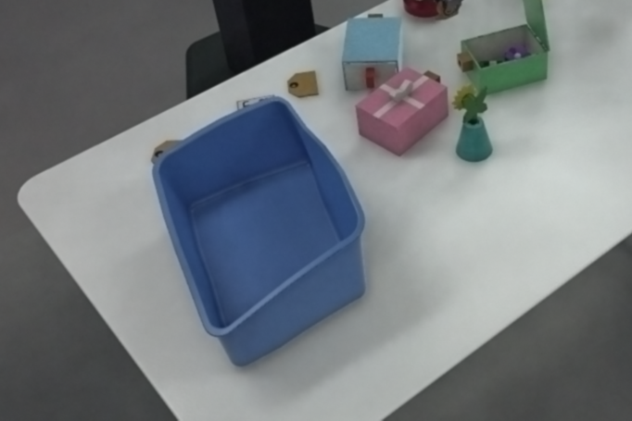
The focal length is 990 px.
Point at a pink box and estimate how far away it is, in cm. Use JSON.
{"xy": [377, 135], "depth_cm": 132.5}
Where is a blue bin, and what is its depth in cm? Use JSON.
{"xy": [233, 206], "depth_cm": 125.3}
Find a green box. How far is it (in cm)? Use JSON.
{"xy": [487, 51], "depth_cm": 145.3}
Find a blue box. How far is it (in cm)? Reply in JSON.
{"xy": [378, 44], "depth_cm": 141.6}
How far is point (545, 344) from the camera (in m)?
2.032
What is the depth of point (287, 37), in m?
2.064
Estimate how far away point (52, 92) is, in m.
2.666
